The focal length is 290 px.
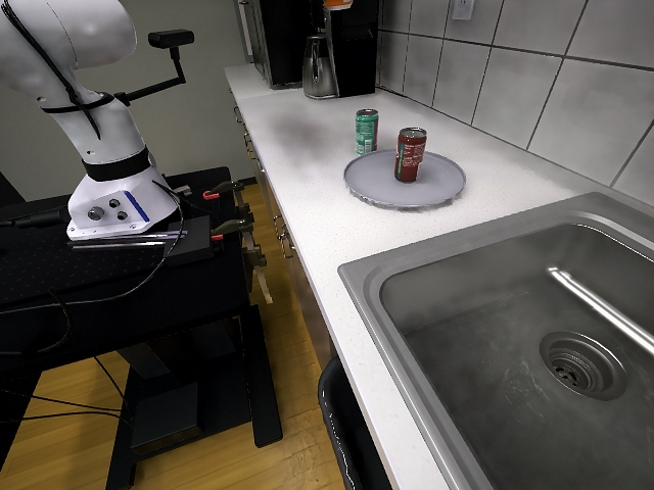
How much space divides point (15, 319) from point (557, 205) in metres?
1.01

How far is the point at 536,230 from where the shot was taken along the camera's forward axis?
50.9 centimetres

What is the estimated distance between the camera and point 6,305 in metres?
0.54

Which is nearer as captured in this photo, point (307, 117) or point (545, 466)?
point (545, 466)

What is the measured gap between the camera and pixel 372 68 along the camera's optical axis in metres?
1.15

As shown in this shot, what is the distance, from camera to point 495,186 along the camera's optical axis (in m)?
0.62

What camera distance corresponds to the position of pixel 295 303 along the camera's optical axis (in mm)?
1488

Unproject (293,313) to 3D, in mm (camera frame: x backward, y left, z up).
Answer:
(-1441, 165, -342)

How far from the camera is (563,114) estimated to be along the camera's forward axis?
0.63 m

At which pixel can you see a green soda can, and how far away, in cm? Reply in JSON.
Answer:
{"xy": [363, 141], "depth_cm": 72.9}

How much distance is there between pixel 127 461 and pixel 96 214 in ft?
2.79

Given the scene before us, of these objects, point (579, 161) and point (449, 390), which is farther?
point (579, 161)

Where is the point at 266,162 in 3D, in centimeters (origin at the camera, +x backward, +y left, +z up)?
(-77.1, 16.1, 21.8)

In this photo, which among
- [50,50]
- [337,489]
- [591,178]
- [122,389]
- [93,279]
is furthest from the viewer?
[122,389]

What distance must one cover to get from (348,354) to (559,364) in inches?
16.48

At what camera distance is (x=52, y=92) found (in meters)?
0.45

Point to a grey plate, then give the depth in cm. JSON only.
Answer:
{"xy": [388, 190], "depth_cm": 62.4}

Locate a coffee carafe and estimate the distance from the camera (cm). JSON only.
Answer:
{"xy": [319, 63], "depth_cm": 112.5}

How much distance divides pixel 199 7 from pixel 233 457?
89.43 inches

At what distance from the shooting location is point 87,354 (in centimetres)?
47.5
